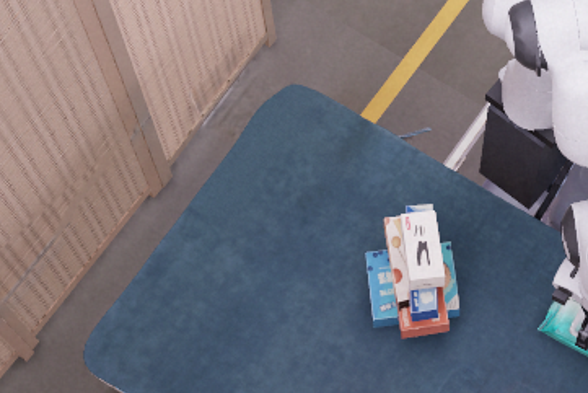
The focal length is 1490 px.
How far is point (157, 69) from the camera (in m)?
3.289
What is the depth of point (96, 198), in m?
3.374
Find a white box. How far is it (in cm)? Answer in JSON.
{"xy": [419, 229], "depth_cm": 267.8}
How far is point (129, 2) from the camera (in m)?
2.993
